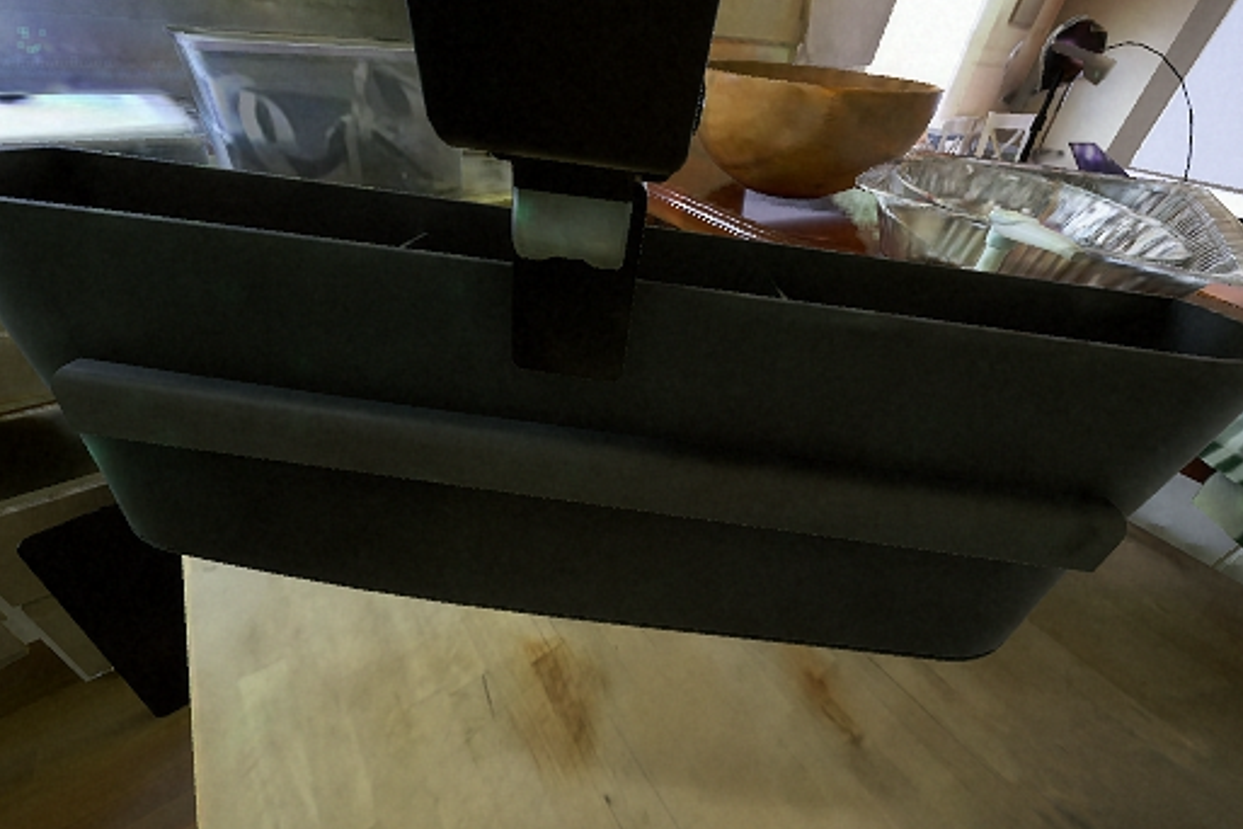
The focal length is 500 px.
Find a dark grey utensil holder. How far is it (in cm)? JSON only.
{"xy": [972, 437], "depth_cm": 10.0}
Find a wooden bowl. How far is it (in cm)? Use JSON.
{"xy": [791, 103], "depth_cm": 49.2}
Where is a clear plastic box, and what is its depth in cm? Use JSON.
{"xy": [275, 47], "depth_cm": 77.2}
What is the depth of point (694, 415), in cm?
10.3
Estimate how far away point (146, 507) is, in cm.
13.7
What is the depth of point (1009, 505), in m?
0.10
